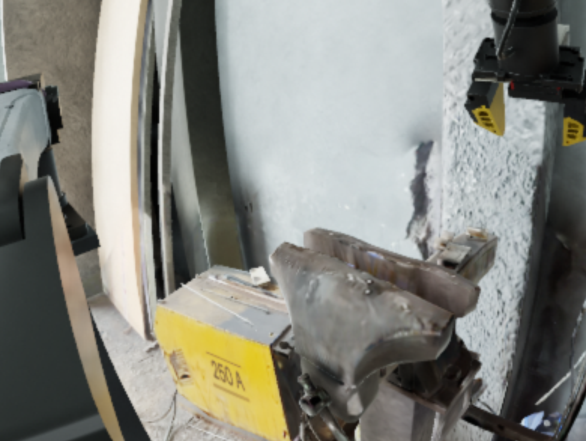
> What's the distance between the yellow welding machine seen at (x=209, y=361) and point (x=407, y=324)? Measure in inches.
35.7
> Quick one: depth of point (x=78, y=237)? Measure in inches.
12.5
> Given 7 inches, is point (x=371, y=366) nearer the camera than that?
no
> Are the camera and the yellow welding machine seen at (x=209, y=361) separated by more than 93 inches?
no
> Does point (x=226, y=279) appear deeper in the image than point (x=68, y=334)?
yes
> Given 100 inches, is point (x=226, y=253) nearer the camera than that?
yes
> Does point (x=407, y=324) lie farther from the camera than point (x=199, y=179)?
no
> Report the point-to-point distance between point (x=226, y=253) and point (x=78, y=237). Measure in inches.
50.8
